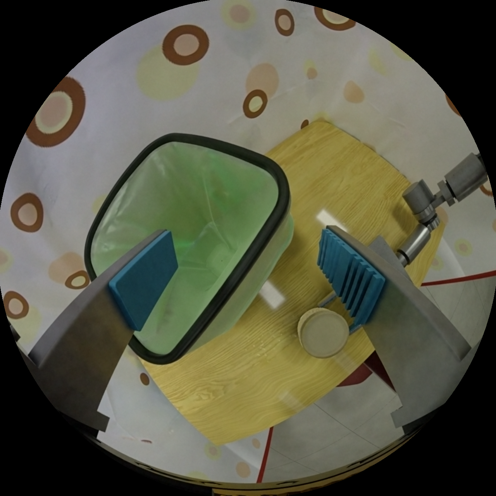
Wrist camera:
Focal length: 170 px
from the fingertips, is the beige jar lid under 0.1 m away
A: Yes
B: No
B: No
Horizontal and vertical move so the jaws point at the spot at (309, 186)?
A: left 0.16 m / up 0.01 m
B: right 0.16 m / up 0.01 m
B: right 0.16 m / up 0.01 m
I need the approach-axis distance from the fingertips to the spot at (263, 292).
A: 1.85 m
B: 0.91 m
C: 0.45 m
D: 0.22 m
D: 0.22 m
In the gripper frame, what's the up/down move from the current aim to the spot at (263, 292)?
A: up 0.21 m
B: down 0.21 m
B: down 0.21 m
How much approach distance remains between the fingertips and the spot at (310, 352)?
A: 0.06 m
B: 0.09 m
A: 0.06 m
